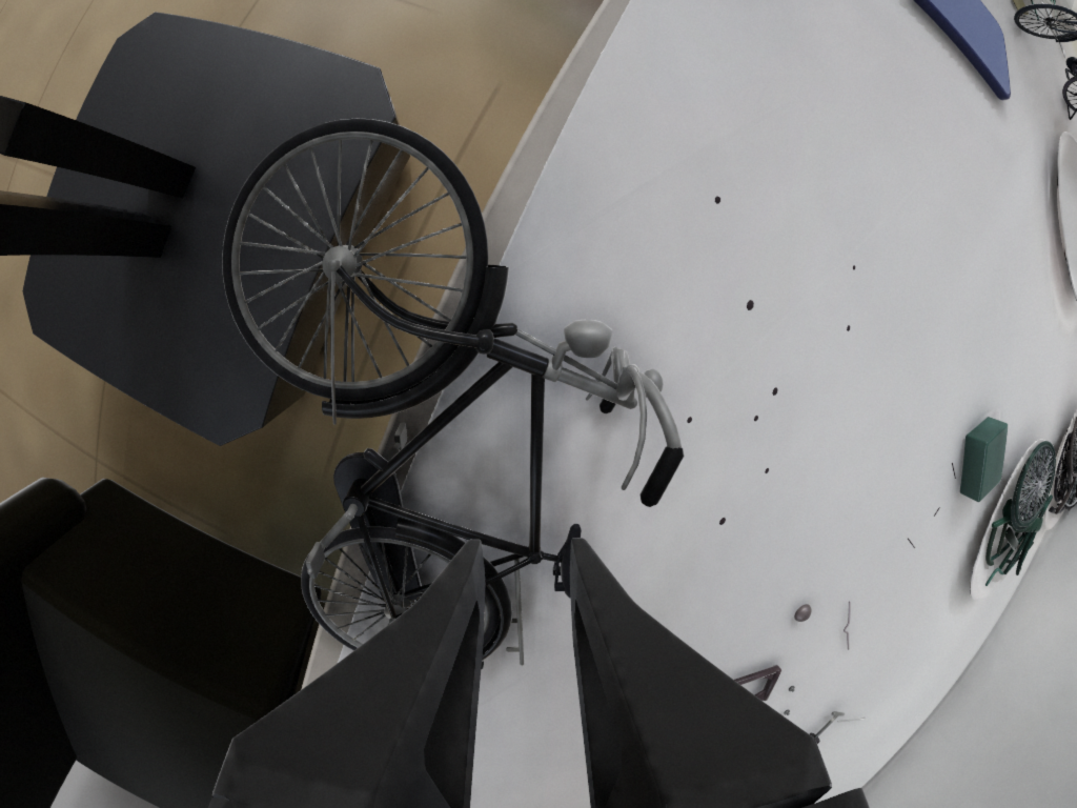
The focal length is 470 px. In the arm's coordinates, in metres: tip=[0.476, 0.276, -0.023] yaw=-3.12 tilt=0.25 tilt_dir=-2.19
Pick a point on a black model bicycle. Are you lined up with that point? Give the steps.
Black model bicycle: at (371, 491)
Where the gripper would land: (508, 488)
Gap right in the image ~ -0.040 m
Gap up in the image ~ 0.011 m
Image right, in the arm's axes = (cos(yaw), sin(yaw)) = (cos(-3.12), sin(-3.12)) = (-1.000, -0.022)
Image up, in the arm's axes = (-sin(yaw), cos(yaw)) = (0.022, -1.000)
Move = gap right * image right + gap up * image up = -0.040 * (-1.000, -0.022) + 0.011 * (0.022, -1.000) = (0.040, -0.010) m
Goal = tip + move = (0.476, 0.276) + (0.040, -0.010) = (0.516, 0.266) m
Length of the move = sqrt(0.040**2 + (-0.010)**2) = 0.041 m
Lined up (within 0.02 m)? 0.041 >= 0.02, so no
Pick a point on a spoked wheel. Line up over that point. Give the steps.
Spoked wheel: at (1016, 507)
Where the gripper would land: (508, 488)
Gap right in the image ~ 0.349 m
Gap up in the image ~ -0.063 m
Image right, in the arm's axes = (cos(yaw), sin(yaw)) = (cos(-3.12), sin(-3.12)) = (-1.000, -0.022)
Image up, in the arm's axes = (-sin(yaw), cos(yaw)) = (0.022, -1.000)
Move = gap right * image right + gap up * image up = 0.349 * (-1.000, -0.022) + (-0.063) * (0.022, -1.000) = (-0.350, 0.055) m
Goal = tip + move = (0.476, 0.276) + (-0.350, 0.055) = (0.126, 0.331) m
Length of the move = sqrt((-0.350)**2 + 0.055**2) = 0.354 m
Already lined up (within 0.02 m)? 0.354 >= 0.02, so no
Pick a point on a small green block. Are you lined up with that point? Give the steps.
Small green block: at (981, 466)
Where the gripper would land: (508, 488)
Gap right in the image ~ 0.262 m
Gap up in the image ~ -0.020 m, after correcting for the viewing angle (in raw pixels, the point is above the landing spot)
Image right, in the arm's axes = (cos(yaw), sin(yaw)) = (cos(-3.12), sin(-3.12)) = (-1.000, -0.022)
Image up, in the arm's axes = (-sin(yaw), cos(yaw)) = (0.022, -1.000)
Move = gap right * image right + gap up * image up = 0.262 * (-1.000, -0.022) + (-0.020) * (0.022, -1.000) = (-0.262, 0.014) m
Goal = tip + move = (0.476, 0.276) + (-0.262, 0.014) = (0.214, 0.290) m
Length of the move = sqrt((-0.262)**2 + 0.014**2) = 0.262 m
Lined up (within 0.02 m)? 0.262 >= 0.02, so no
